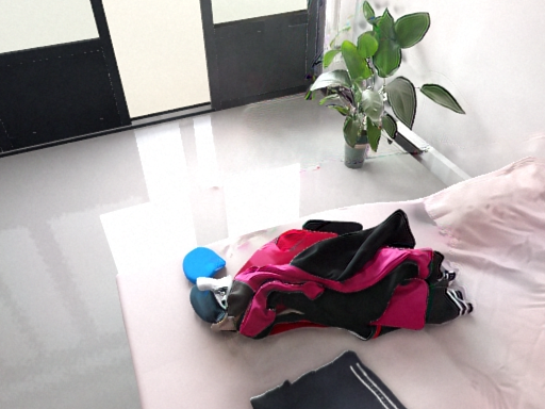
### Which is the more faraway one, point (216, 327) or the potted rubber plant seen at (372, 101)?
The potted rubber plant seen at (372, 101)

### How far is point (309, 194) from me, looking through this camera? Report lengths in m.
About 2.35 m

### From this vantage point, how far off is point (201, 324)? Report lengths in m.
About 1.14 m

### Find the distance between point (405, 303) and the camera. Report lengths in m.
About 1.11 m

